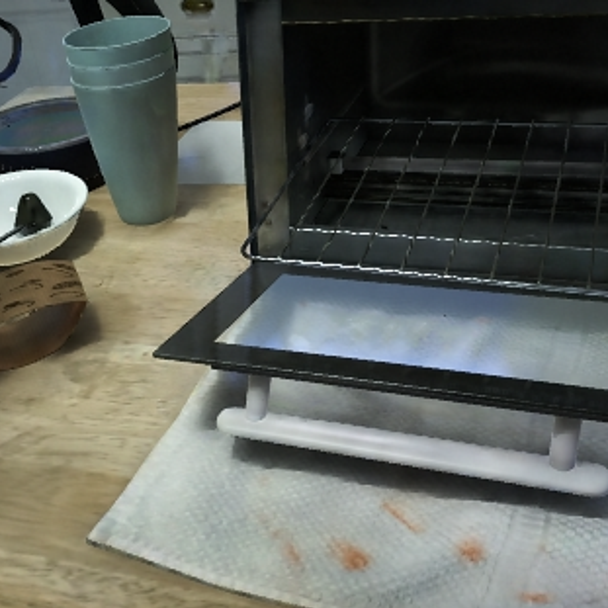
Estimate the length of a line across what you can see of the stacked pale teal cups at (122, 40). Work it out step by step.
True span ≈ 8.5 cm
Edges: (64, 49), (171, 34)
Apparent span = sqrt((171 - 64)^2 + (49 - 34)^2) = 108 px
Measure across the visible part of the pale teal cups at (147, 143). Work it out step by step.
True span ≈ 7.2 cm
Edges: (94, 153), (177, 139)
Apparent span = sqrt((177 - 94)^2 + (153 - 139)^2) = 84 px
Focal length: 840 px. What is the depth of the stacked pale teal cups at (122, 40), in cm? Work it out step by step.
Distance from the camera = focal length * true span / apparent span = 840 * 8.5 / 108 = 66.1 cm
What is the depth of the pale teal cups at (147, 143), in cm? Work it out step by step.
Distance from the camera = focal length * true span / apparent span = 840 * 7.2 / 84 = 72.0 cm
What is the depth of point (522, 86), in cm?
69.6
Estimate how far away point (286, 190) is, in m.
0.584
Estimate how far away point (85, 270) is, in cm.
69.1
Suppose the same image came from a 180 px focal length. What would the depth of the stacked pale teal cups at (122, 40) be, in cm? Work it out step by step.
Distance from the camera = focal length * true span / apparent span = 180 * 8.5 / 108 = 14.2 cm
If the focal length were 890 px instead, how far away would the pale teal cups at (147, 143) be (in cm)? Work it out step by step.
Distance from the camera = focal length * true span / apparent span = 890 * 7.2 / 84 = 76.3 cm
